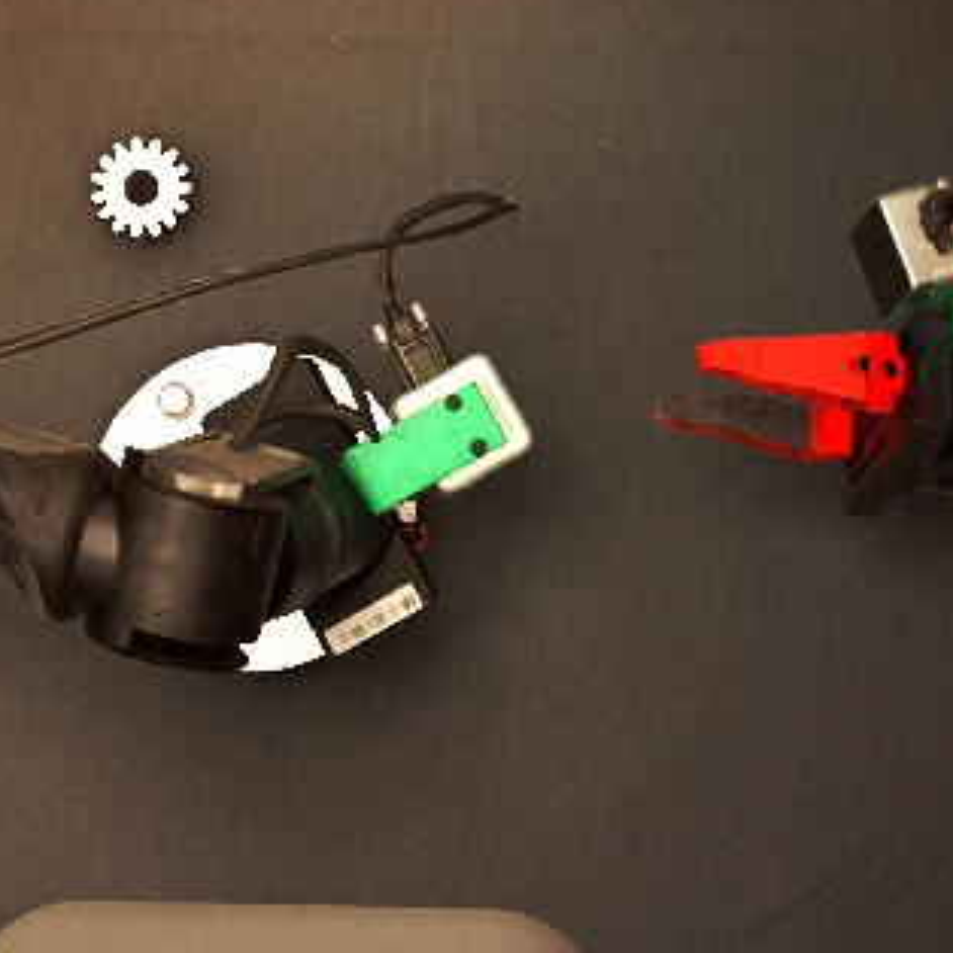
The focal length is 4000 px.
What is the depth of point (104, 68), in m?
1.699
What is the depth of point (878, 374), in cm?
148.5
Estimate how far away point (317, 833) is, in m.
1.681
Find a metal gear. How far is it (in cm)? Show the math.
Location: (113, 177)
Edge pixels: (100, 211), (188, 167)
Size in pixels = √((188 − 100)² + (211 − 167)²) = 98 px
True size ≈ 4.1 cm
Distance from the camera = focal length × true size / size in pixels = 4000 × 4.1 / 98 = 167.3 cm
